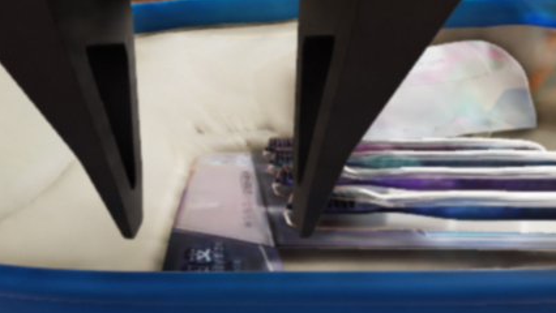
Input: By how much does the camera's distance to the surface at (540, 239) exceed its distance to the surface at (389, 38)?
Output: 3.1 inches
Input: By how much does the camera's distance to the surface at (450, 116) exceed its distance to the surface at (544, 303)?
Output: 8.6 inches
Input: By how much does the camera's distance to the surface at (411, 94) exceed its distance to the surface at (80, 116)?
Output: 8.5 inches
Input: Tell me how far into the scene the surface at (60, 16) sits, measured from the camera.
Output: 2.6 inches
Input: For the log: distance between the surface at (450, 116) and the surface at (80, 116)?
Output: 11.1 inches
